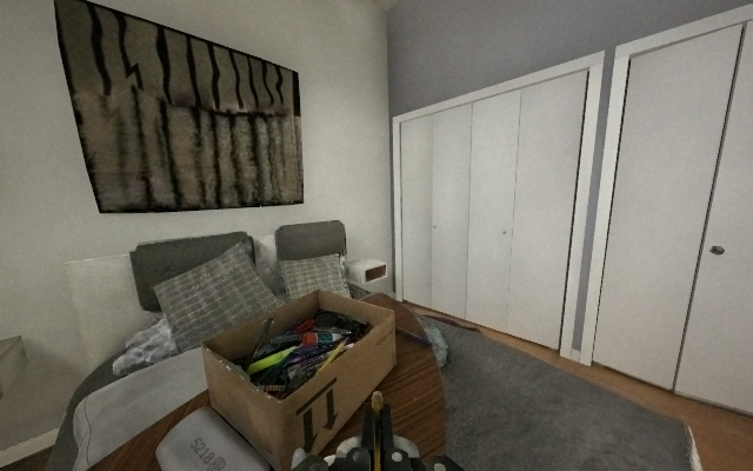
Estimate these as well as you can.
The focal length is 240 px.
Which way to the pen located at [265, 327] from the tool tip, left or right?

left

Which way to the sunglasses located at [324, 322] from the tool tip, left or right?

left

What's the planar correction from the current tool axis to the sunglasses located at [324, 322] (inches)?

4.3 to the left / 1.7 down

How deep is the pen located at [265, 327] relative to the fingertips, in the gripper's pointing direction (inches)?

8.7

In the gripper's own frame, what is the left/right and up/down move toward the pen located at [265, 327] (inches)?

6.8 to the left / 0.5 down

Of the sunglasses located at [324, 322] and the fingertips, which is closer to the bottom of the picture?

the fingertips

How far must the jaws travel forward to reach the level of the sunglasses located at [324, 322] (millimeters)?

354

